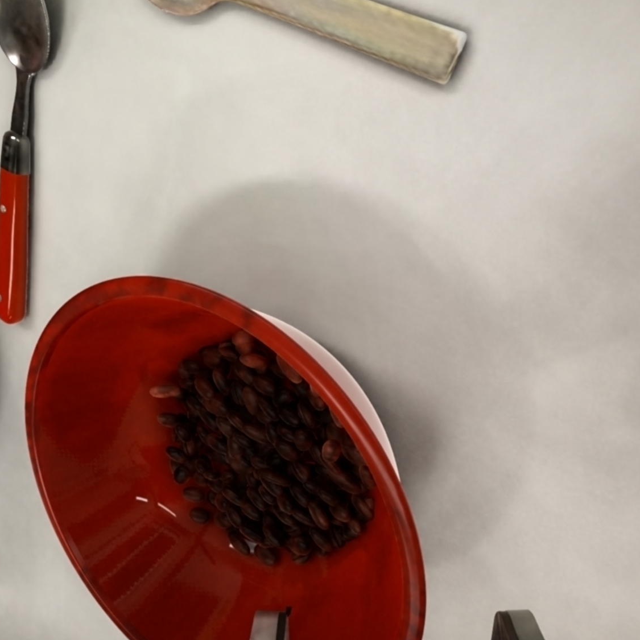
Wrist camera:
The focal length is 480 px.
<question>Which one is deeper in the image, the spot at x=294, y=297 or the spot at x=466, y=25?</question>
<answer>The spot at x=294, y=297.</answer>
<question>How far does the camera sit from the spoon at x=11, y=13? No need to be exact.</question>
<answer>Around 21 centimeters.</answer>
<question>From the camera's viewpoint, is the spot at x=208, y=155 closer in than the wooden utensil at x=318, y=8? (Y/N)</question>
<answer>N.</answer>
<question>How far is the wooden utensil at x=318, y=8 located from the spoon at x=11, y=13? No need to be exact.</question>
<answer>Around 15 centimeters.</answer>
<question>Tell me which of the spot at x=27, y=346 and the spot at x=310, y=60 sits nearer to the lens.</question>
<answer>The spot at x=310, y=60.</answer>
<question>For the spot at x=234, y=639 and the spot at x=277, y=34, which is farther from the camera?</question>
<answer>The spot at x=234, y=639.</answer>
